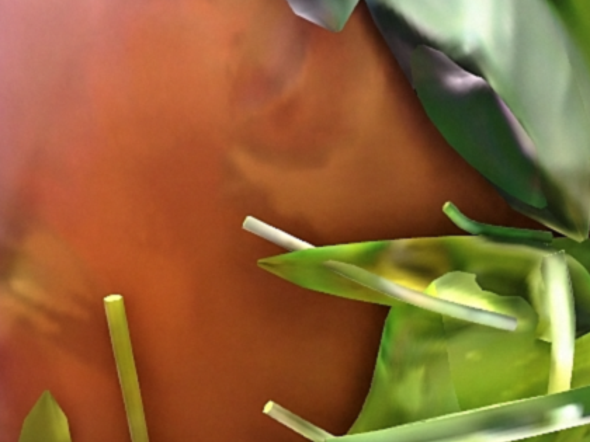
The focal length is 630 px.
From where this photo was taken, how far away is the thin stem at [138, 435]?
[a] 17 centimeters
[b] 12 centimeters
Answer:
b
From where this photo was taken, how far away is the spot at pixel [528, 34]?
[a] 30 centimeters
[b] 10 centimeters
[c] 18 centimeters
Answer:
b
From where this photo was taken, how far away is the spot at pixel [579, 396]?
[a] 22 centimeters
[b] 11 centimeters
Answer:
b
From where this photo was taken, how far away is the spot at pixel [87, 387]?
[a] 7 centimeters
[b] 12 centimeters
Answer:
b
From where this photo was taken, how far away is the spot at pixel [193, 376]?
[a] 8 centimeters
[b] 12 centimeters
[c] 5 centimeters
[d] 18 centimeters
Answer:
b
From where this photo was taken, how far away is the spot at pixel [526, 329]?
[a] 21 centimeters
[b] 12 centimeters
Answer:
b
